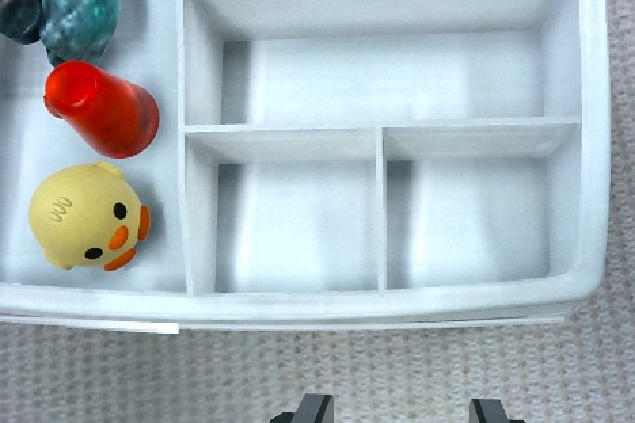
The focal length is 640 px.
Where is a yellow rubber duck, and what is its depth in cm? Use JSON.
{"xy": [94, 216], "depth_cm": 19.4}
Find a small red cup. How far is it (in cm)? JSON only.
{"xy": [82, 92], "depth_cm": 19.4}
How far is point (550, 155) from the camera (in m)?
0.208
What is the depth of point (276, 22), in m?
0.214
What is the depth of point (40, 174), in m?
0.228
